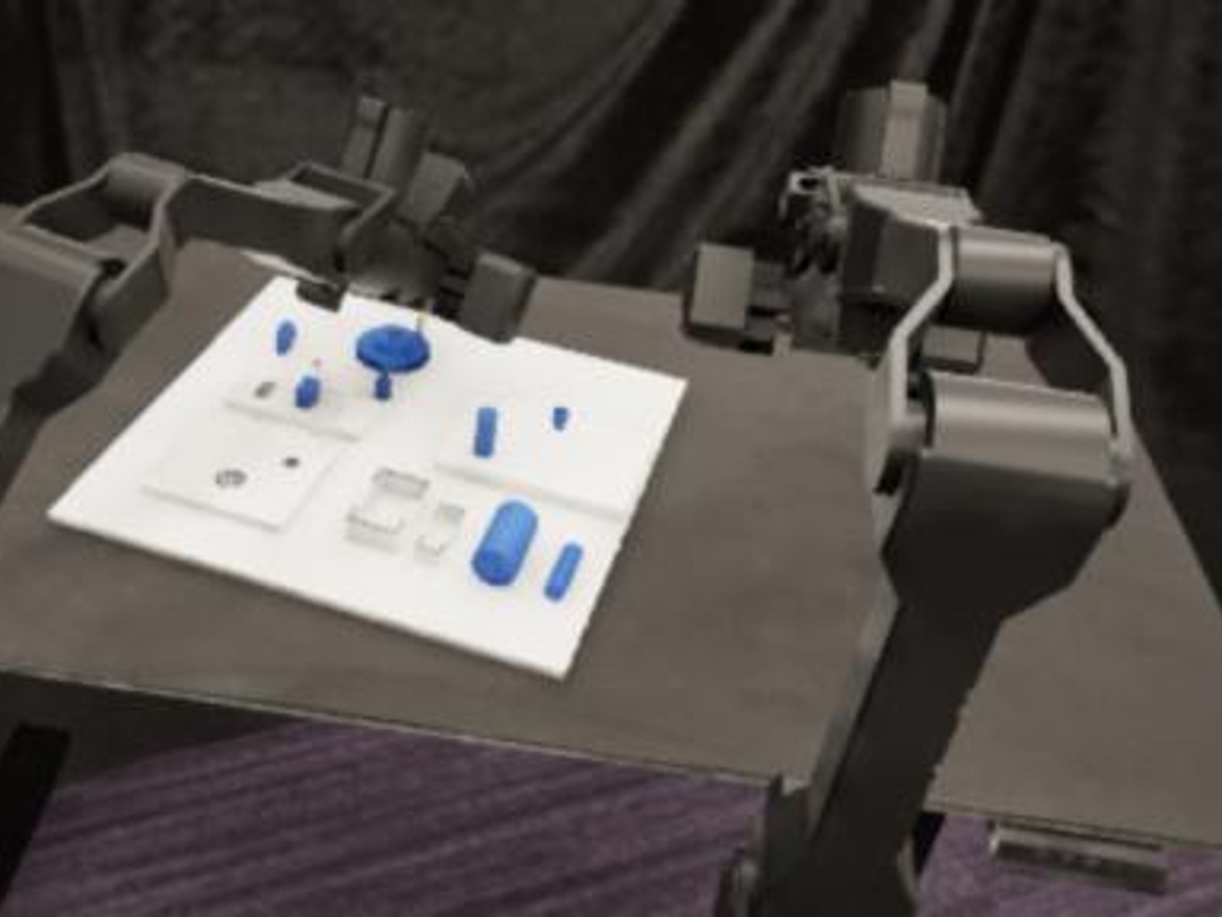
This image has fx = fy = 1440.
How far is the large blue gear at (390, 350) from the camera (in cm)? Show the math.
Real size ≈ 6.2 cm
Edges: (356, 350), (429, 350)
Apparent size = 429 - 356 = 73 px
Distance from the camera = focal length · real size / apparent size = 1440 · 6.2 / 73 = 122.3 cm
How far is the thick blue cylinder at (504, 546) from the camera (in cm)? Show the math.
Real size ≈ 6.5 cm
Edges: (486, 582), (526, 503)
Apparent size = √((526 - 486)² + (582 - 503)²) = 89 px
Distance from the camera = focal length · real size / apparent size = 1440 · 6.5 / 89 = 105.2 cm
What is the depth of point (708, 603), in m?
1.01
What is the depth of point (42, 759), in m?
1.77
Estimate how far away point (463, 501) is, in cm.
107.1
